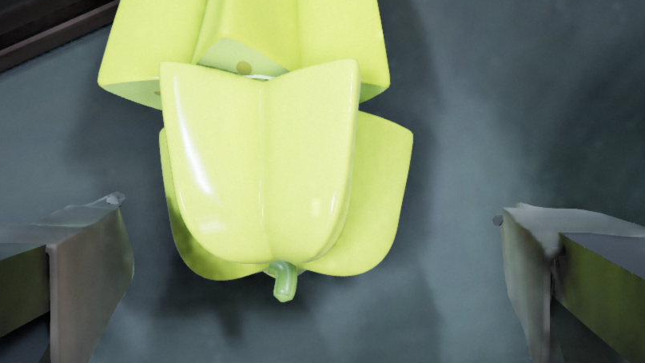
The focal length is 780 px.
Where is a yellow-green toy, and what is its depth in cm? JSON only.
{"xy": [243, 198], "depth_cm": 12.6}
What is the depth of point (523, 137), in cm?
17.7
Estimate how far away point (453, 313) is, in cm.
16.2
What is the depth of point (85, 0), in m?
0.174
